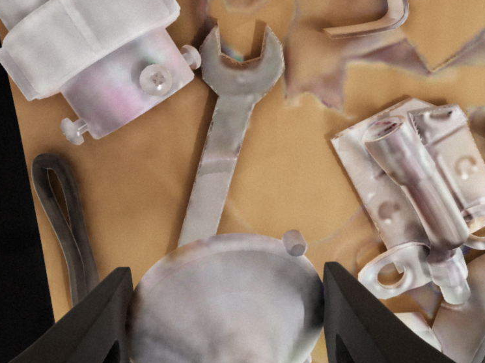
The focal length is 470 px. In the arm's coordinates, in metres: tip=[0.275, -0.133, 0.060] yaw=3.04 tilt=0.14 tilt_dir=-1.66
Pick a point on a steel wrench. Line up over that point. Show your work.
Steel wrench: at (235, 94)
Spot straight below the gripper: (229, 201)
Offset right in the image ≈ 0.002 m
Offset up in the image ≈ 0.035 m
Image right, in the arm's axes = (cos(yaw), sin(yaw)) = (cos(3.04), sin(3.04)) = (-0.995, 0.101)
Image up, in the arm's axes = (-sin(yaw), cos(yaw)) = (-0.101, -0.995)
Move = offset right × image right + offset up × image up = 0.002 × (-0.995, 0.101) + 0.035 × (-0.101, -0.995) = (-0.006, -0.035) m
Goal = tip + move = (0.275, -0.133) + (-0.006, -0.035) = (0.269, -0.168) m
Distance to move = √((-0.006)² + (-0.035)²) = 0.036 m
Lined up before the move (within 0.02 m)? 0.036 ≥ 0.02, so no
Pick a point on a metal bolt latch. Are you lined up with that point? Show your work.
Metal bolt latch: at (420, 183)
Spot straight below the gripper: (229, 201)
Offset right in the image ≈ 0.053 m
Offset up in the image ≈ 0.012 m
Image right, in the arm's axes = (cos(yaw), sin(yaw)) = (cos(3.04), sin(3.04)) = (-0.995, 0.101)
Image up, in the arm's axes = (-sin(yaw), cos(yaw)) = (-0.101, -0.995)
Move = offset right × image right + offset up × image up = 0.053 × (-0.995, 0.101) + 0.012 × (-0.101, -0.995) = (-0.054, -0.007) m
Goal = tip + move = (0.275, -0.133) + (-0.054, -0.007) = (0.221, -0.140) m
Distance to move = √((-0.054)² + (-0.007)²) = 0.054 m
Lined up (within 0.02 m)? 0.054 ≥ 0.02, so no
